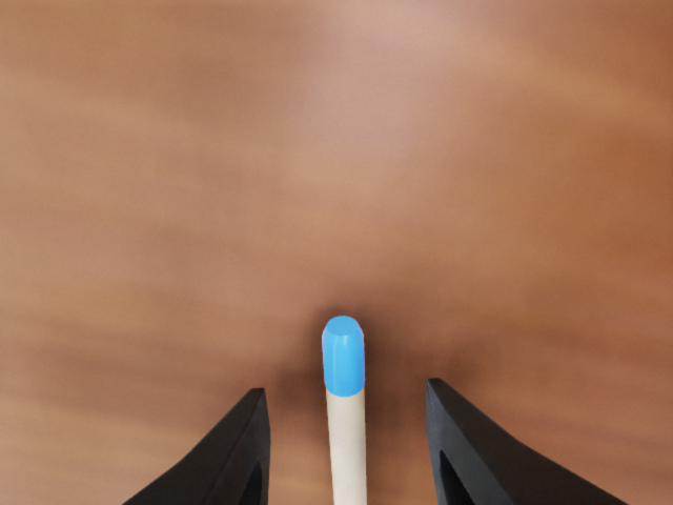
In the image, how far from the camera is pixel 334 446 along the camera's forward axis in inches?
4.36

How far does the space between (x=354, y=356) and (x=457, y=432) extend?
0.022m

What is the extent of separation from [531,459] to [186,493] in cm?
4.7

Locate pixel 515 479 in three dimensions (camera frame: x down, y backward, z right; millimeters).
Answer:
(29, -67, 23)

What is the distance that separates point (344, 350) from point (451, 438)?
0.024 metres

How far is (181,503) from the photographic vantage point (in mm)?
66

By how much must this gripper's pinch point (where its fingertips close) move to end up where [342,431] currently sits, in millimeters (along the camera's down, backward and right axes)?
(3, 8, -1)

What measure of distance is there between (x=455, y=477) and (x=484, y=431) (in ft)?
0.076

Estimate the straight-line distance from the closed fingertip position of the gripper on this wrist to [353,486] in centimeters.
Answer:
1.8

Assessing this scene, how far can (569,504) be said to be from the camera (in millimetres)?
61

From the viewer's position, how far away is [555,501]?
6.2cm

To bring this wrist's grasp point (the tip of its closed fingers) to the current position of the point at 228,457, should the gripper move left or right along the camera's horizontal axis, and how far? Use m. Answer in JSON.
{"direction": "left", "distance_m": 0.018}

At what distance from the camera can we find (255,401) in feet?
0.334

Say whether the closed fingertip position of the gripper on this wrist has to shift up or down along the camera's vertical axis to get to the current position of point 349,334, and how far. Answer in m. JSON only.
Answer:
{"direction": "up", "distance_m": 0.019}

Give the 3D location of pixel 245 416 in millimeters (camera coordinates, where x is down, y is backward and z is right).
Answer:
(29, -94, -16)

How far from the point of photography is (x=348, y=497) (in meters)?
0.118

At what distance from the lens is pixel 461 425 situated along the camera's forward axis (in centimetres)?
8.5

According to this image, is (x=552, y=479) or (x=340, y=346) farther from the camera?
(x=340, y=346)

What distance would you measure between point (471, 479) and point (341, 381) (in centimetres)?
3.0

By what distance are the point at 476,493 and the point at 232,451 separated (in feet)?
0.122

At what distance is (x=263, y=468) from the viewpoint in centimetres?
10.4

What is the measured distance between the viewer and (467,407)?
0.303 ft

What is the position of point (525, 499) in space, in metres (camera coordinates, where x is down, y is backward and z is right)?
(0.029, -0.063, 0.022)

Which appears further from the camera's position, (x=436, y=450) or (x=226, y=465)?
(x=436, y=450)
